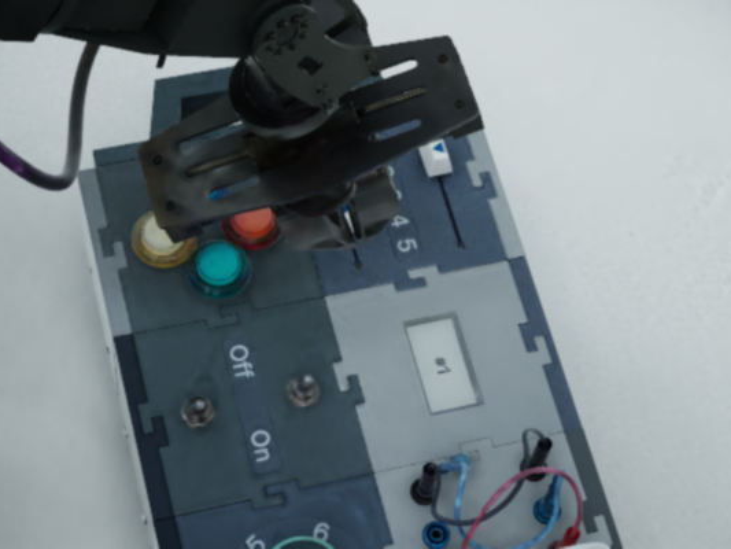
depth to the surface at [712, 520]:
40.0 inches.
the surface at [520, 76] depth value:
44.9 inches.
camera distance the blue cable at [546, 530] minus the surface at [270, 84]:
4.8 inches.
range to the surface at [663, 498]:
40.1 inches.
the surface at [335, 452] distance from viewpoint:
36.3 inches.
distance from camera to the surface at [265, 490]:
35.8 inches.
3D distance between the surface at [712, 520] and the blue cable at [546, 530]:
7.0 inches.
